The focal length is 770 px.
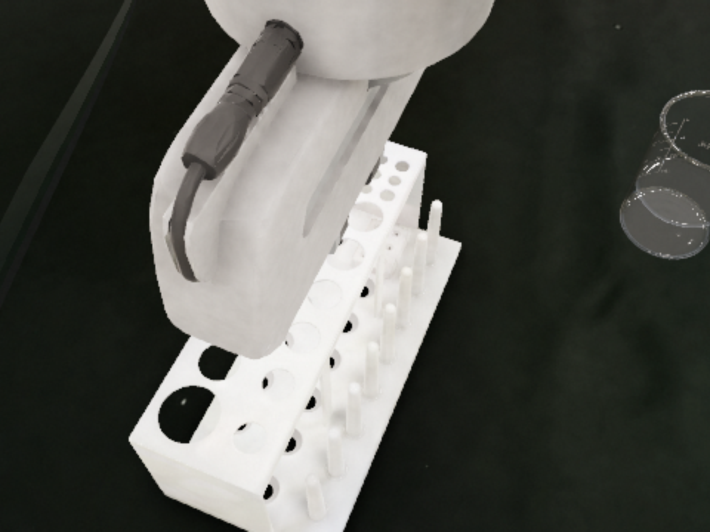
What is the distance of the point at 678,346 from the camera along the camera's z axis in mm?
496

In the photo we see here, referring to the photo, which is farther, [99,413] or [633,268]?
[633,268]

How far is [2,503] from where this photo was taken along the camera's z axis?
0.44m

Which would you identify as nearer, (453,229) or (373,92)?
(373,92)

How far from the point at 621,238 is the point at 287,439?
0.30m

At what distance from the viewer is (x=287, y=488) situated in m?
0.44

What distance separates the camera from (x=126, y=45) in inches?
25.64

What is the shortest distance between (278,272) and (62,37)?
1.758ft

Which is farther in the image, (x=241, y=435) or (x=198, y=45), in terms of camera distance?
(x=198, y=45)

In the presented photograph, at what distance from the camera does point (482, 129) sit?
1.972 feet

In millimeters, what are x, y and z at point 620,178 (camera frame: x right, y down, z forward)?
(199, -66, 575)

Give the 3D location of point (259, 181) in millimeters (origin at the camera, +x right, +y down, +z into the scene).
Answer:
(-24, -21, 193)

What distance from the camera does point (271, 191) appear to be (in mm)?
192

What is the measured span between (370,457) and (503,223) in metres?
0.20

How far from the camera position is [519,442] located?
1.510 ft

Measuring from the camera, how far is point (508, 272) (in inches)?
20.76

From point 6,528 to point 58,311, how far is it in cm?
13.9
